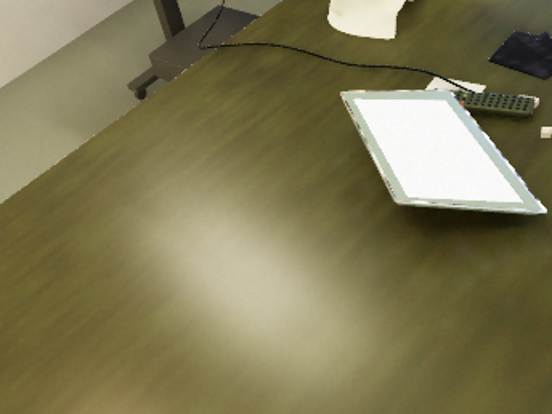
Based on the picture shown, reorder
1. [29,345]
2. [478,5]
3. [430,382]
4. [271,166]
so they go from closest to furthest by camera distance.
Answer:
[430,382] → [29,345] → [271,166] → [478,5]

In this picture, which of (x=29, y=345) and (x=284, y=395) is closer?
(x=284, y=395)

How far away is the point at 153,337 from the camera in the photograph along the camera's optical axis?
0.88 metres

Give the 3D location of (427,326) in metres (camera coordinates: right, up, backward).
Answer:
(0.200, -0.161, -0.821)

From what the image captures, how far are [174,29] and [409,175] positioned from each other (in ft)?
6.34

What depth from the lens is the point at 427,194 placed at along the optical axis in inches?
34.77

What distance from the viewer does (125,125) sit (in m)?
1.28

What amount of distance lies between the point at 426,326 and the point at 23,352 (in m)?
0.61

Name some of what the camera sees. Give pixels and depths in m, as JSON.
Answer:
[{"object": "white cloth", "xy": [373, 10], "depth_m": 1.354}, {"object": "tablet", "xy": [429, 140], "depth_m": 0.984}]

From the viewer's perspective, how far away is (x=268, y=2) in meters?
3.11

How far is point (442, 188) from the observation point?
0.90 metres

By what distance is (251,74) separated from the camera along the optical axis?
1.33 m

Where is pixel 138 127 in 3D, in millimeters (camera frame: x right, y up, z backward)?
(-298, 171, -1269)

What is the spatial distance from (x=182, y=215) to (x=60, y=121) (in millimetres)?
1907

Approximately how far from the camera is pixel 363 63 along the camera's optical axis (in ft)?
4.19

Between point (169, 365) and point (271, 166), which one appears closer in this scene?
point (169, 365)

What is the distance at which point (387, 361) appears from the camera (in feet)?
2.60

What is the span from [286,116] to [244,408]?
61.8 cm
